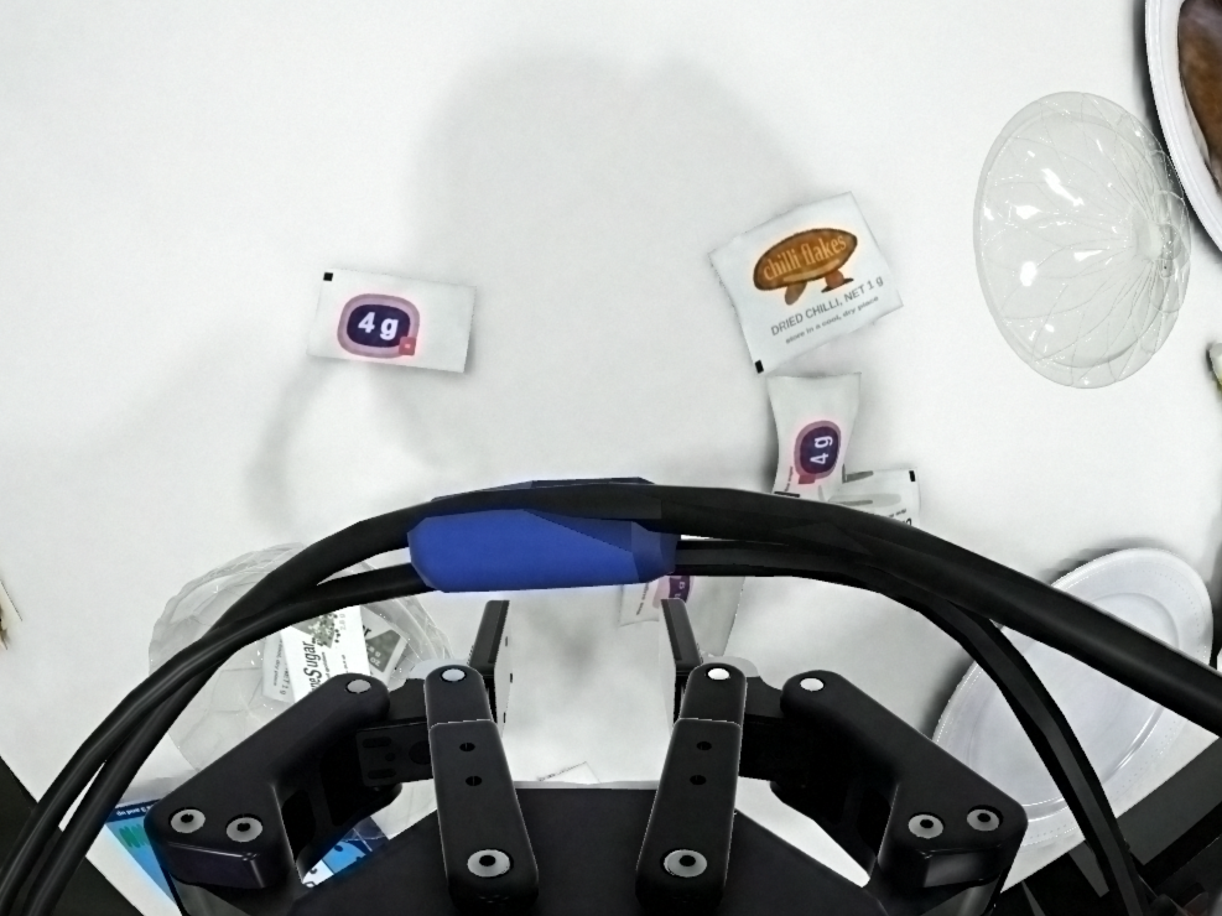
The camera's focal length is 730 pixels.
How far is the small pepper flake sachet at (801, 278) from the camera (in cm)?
26.8
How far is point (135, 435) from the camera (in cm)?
26.6
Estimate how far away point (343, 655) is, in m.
0.269
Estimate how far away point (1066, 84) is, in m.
0.236
